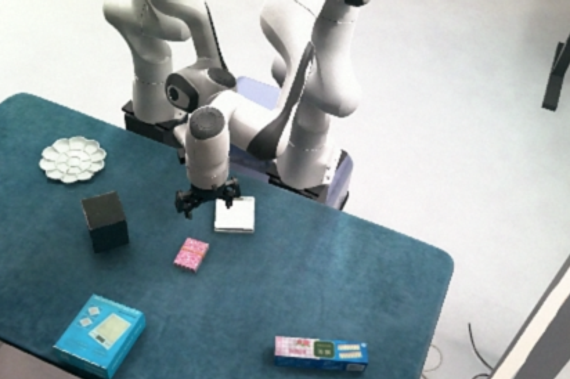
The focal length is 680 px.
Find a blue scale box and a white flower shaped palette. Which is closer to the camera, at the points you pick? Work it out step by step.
Blue scale box: at (87, 346), depth ≈ 148.2 cm
White flower shaped palette: at (82, 163), depth ≈ 190.9 cm
Depths: 148.2 < 190.9
Closer: blue scale box
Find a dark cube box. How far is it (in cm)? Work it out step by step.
Location: (104, 234)
Opposite edges: (99, 195), (113, 247)
Span in pixels = √((113 - 99)² + (247 - 195)²) = 54 px
Actual span ≈ 13.6 cm
Depth = focal length × actual span / span in pixels = 680 × 13.6 / 54 = 171.3 cm
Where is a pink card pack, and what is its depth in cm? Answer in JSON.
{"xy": [197, 251], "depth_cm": 173.1}
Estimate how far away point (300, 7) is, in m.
1.347
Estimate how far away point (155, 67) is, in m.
1.907
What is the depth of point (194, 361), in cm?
154.8
